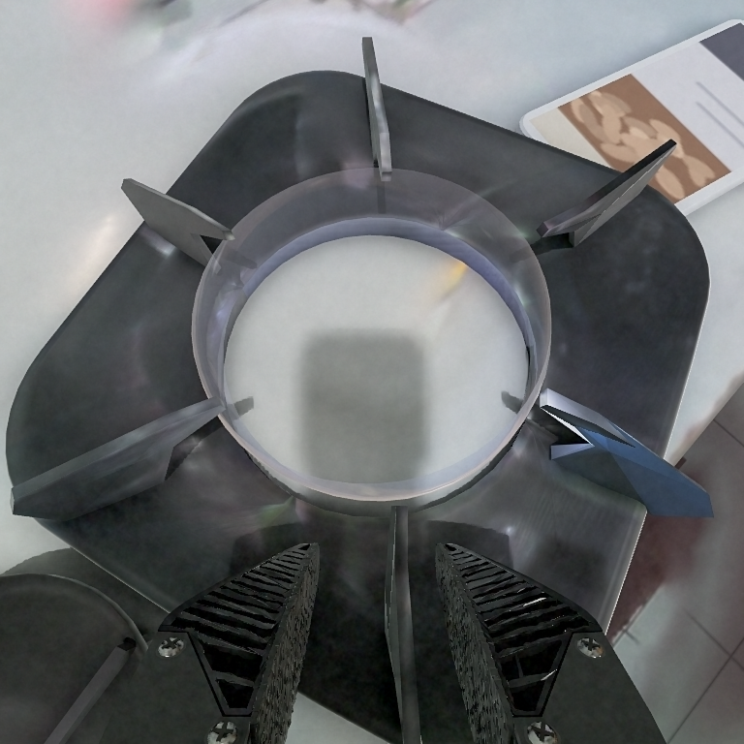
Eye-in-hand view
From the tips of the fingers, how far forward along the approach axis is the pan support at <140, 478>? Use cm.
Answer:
About 1.6 centimetres.
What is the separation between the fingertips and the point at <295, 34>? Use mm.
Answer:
About 281 millimetres.
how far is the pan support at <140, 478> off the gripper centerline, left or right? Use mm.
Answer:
80 millimetres to the left.
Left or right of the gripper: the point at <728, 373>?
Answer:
Right.
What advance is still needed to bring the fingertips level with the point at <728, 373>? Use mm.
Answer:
About 63 millimetres.
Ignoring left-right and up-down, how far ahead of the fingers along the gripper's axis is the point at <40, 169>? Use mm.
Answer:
About 120 millimetres.
